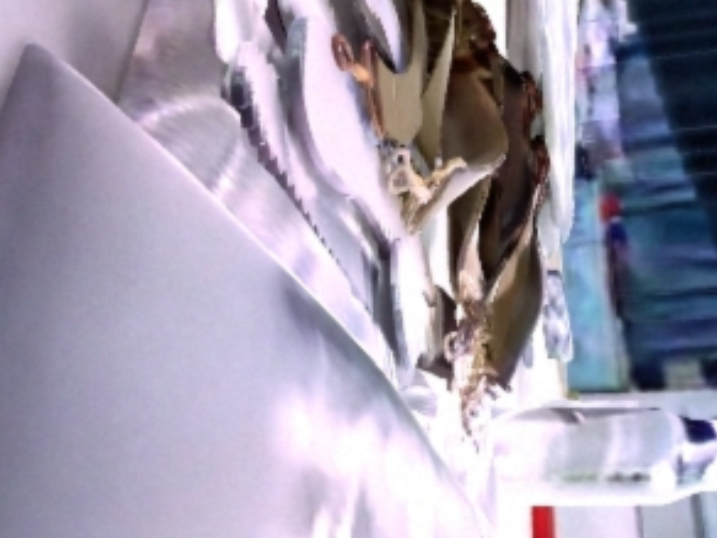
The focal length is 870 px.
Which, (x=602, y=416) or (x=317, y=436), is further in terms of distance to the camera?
(x=602, y=416)

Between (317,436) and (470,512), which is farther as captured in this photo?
(470,512)

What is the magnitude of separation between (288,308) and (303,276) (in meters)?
0.054

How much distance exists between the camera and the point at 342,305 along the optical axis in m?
0.327

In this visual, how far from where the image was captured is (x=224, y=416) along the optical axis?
208 millimetres

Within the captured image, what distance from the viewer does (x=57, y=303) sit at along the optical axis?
0.187 meters

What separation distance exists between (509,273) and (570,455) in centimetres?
17.3

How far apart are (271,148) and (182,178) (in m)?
0.088

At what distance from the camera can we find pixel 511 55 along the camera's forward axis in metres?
1.419

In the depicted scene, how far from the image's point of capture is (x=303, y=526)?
0.740ft

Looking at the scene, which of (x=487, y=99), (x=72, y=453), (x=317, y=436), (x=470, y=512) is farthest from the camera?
(x=487, y=99)

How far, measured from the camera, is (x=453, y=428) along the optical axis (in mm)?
500

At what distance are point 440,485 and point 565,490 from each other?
0.385 meters

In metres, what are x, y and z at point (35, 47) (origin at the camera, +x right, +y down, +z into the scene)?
(-0.081, -0.056, 0.218)

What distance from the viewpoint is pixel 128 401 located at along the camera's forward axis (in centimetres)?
18.8

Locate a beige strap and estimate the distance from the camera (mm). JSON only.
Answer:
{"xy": [430, 148], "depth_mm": 528}

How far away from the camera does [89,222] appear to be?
19.8 cm

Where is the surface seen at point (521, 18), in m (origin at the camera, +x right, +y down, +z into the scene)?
(0.272, -0.417, 1.431)

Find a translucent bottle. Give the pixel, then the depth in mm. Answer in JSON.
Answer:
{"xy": [563, 450], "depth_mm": 697}
